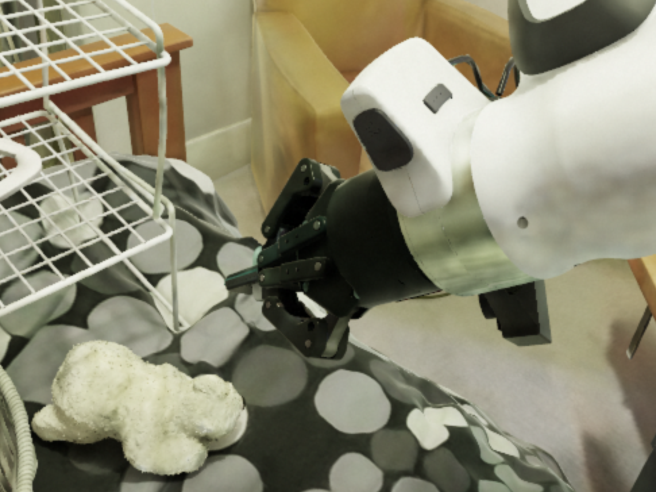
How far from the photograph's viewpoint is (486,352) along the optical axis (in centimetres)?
190.3

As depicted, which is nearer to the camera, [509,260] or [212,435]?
[509,260]

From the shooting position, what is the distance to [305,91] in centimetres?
163.2

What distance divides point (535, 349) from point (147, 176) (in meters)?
1.24

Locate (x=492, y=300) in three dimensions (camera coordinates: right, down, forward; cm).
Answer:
(9.2, 3.1, 42.0)

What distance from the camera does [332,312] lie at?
0.43 meters

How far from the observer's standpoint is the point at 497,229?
325 millimetres

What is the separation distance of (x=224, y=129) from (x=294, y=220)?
1.92 m

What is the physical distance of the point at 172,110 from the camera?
112.3cm

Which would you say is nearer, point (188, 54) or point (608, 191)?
point (608, 191)

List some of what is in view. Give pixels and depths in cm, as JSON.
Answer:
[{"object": "wire shelf", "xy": [16, 97], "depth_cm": 51.2}, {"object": "white clothes hanger", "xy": [2, 191], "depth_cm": 43.0}, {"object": "cream plush animal", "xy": [135, 398], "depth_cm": 65.3}]

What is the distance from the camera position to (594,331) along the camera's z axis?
78.16 inches

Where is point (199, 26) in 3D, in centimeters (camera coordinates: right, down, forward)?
(-36.0, -61.3, 209.6)

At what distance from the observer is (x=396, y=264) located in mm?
377

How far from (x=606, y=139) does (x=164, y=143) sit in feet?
1.47

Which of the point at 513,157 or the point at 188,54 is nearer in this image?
the point at 513,157

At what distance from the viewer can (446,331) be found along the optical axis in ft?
6.40

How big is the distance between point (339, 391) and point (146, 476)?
0.21 meters
